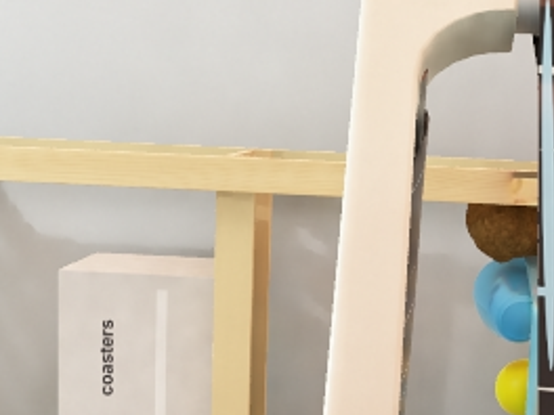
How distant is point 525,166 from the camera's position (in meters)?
1.74

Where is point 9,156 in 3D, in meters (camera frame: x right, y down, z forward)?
(-0.345, -0.065, 1.518)

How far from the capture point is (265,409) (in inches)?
71.63

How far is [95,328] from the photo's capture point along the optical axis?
5.311 feet

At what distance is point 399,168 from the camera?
0.23 m

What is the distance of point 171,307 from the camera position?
5.260 feet

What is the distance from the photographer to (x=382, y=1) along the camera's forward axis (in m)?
0.25

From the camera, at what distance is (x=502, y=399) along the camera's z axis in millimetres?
1488

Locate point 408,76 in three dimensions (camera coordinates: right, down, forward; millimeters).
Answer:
(28, -28, 240)

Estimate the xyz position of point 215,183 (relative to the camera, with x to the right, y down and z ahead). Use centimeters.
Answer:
(-7.9, -3.0, 148.9)

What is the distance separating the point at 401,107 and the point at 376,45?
0.02m

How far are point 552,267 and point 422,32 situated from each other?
61 mm

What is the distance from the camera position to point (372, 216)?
221mm

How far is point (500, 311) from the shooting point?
1.46 m
